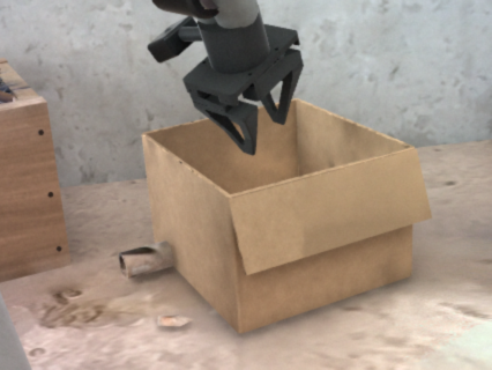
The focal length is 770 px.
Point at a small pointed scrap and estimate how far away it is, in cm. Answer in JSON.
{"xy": [176, 322], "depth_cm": 72.4}
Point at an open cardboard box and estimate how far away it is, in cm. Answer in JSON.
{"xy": [307, 241], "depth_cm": 67.6}
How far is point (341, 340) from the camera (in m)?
0.69
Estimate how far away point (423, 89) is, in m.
1.07
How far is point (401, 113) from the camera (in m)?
1.08
